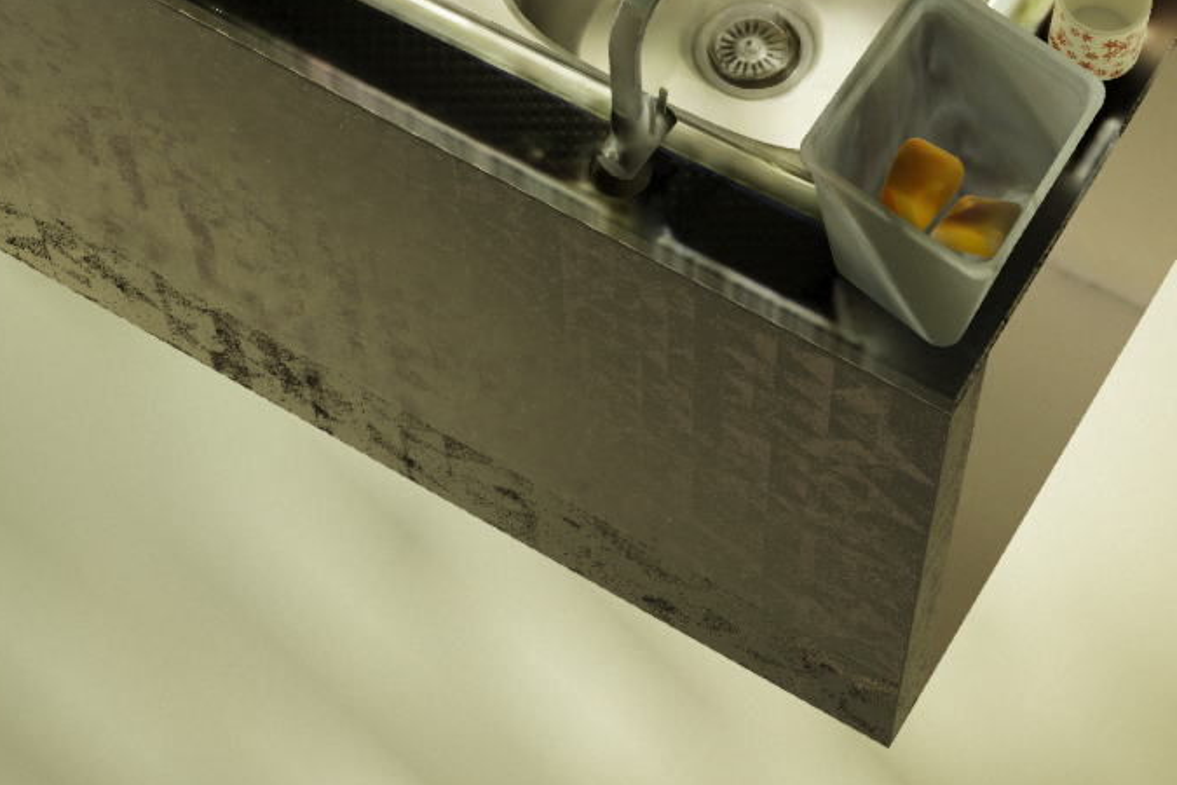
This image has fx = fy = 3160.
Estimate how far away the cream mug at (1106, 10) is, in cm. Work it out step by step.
True span: about 8.0 cm
Edge pixels: (1055, 1), (1148, 19)
Span in pixels = sqrt((1148 - 1055)^2 + (19 - 1)^2) = 95 px
Depth = focal length * true span / span in pixels = 3160 * 8.0 / 95 = 266.1 cm
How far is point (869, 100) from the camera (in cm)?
262.0
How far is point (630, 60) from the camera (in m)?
2.545
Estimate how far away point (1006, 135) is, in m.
2.700
